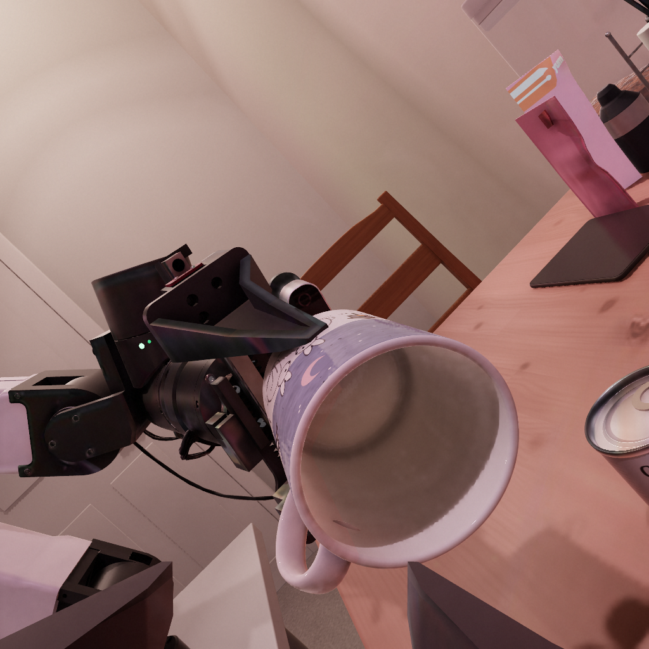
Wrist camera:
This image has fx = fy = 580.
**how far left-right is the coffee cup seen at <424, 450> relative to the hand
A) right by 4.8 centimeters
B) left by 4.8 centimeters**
A) right by 4.8 centimeters

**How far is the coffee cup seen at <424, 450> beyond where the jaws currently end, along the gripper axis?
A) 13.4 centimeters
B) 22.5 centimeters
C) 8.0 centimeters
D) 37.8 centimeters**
A) 13.4 centimeters

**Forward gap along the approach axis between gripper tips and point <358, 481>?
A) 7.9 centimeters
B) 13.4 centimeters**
B) 13.4 centimeters

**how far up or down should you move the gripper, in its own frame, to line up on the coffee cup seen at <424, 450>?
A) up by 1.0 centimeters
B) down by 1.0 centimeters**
B) down by 1.0 centimeters

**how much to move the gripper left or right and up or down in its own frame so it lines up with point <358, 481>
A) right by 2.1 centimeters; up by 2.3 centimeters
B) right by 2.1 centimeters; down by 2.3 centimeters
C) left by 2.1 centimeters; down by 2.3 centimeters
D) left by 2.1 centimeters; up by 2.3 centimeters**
B) right by 2.1 centimeters; down by 2.3 centimeters

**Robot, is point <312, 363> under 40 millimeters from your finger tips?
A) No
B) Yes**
A) No

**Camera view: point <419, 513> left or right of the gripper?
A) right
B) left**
A) right

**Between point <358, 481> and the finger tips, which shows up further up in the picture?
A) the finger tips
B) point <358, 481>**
B) point <358, 481>

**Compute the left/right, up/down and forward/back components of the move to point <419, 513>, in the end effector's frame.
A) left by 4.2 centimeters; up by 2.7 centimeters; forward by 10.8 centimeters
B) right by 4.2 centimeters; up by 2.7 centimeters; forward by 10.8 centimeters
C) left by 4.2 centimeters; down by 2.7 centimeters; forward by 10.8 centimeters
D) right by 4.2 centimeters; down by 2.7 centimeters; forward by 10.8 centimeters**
D) right by 4.2 centimeters; down by 2.7 centimeters; forward by 10.8 centimeters

